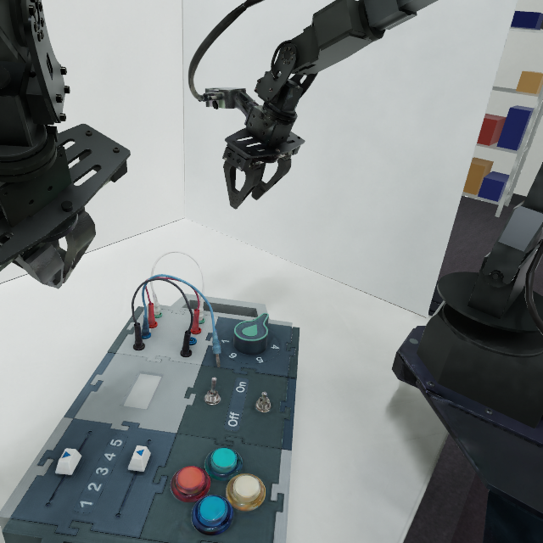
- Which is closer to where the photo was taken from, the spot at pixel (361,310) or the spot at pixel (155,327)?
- the spot at pixel (155,327)
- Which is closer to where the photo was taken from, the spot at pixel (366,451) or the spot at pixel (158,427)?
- the spot at pixel (158,427)
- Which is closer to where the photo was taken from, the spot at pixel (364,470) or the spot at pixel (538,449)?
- the spot at pixel (538,449)
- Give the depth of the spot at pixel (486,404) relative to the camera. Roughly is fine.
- 18 inches
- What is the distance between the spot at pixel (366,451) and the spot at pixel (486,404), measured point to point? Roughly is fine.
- 6 inches
